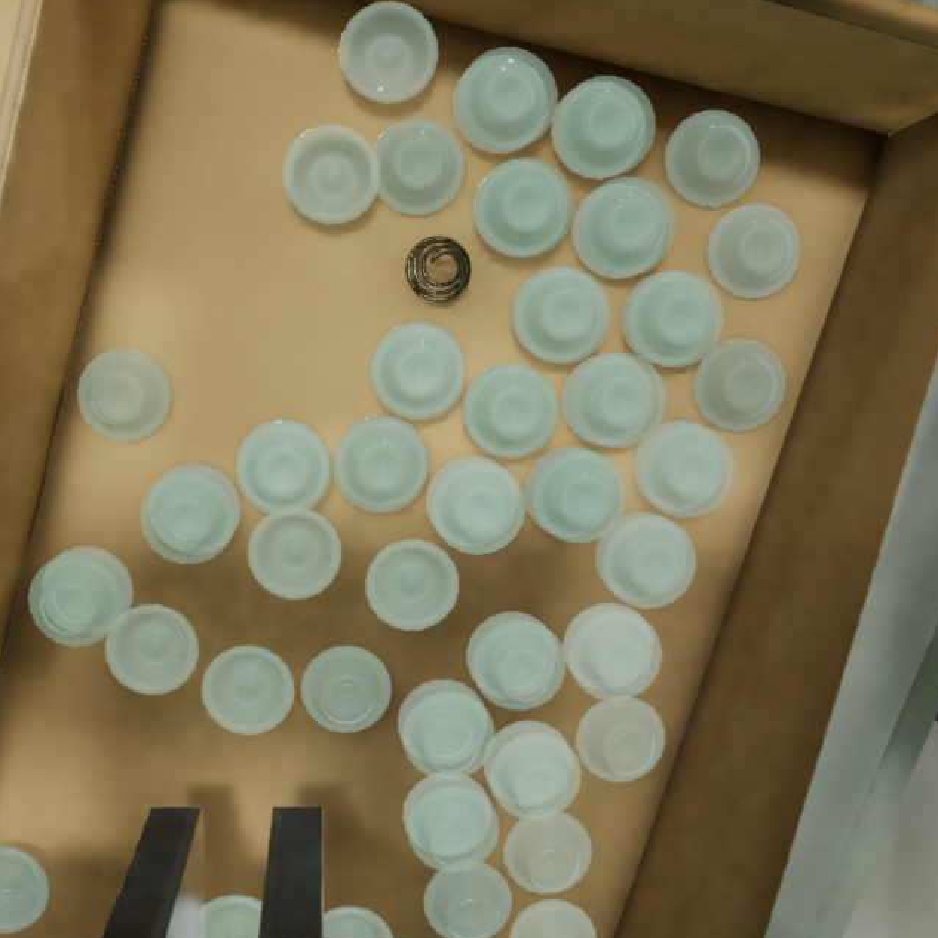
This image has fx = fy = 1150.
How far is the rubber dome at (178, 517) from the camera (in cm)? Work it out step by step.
True span ~ 1.4 cm
Edge pixels: (141, 517), (235, 517)
Apparent span = 235 - 141 = 94 px
Distance from the camera = focal length * true span / apparent span = 1150 * 1.4 / 94 = 17.1 cm
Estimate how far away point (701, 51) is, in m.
0.147
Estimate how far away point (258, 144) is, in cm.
16.6
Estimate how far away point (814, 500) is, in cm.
15.0
